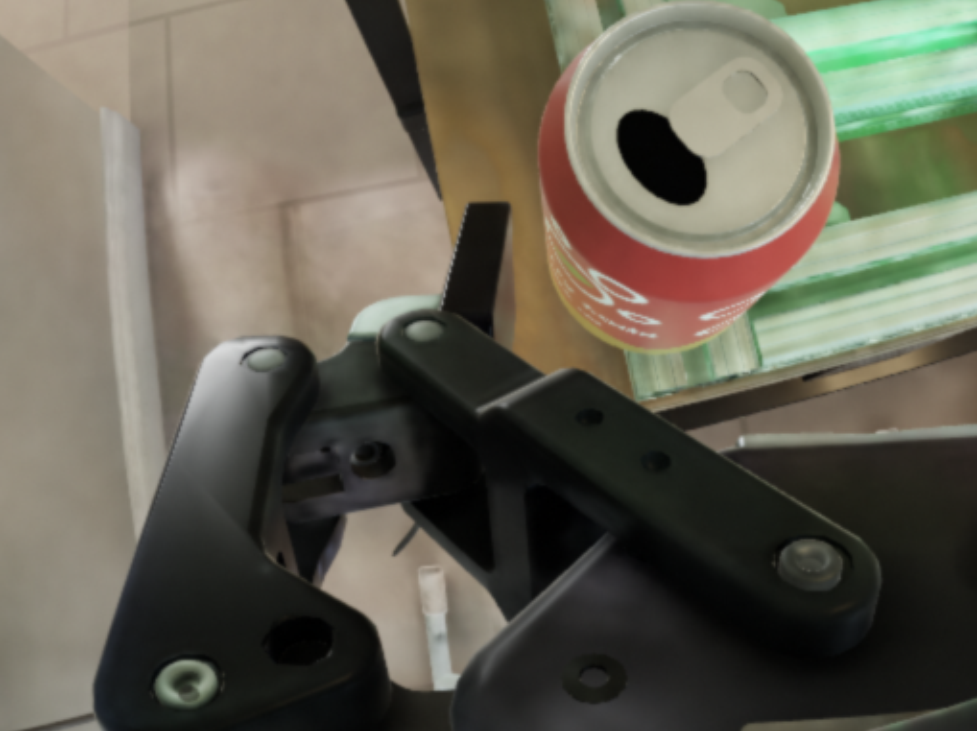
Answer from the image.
Would the red can go between two walls 1.7 in apart? Return a boolean. Answer: false
Along the viewing direction, how far away is the red can (inches)? Round it. Answer: 8 in
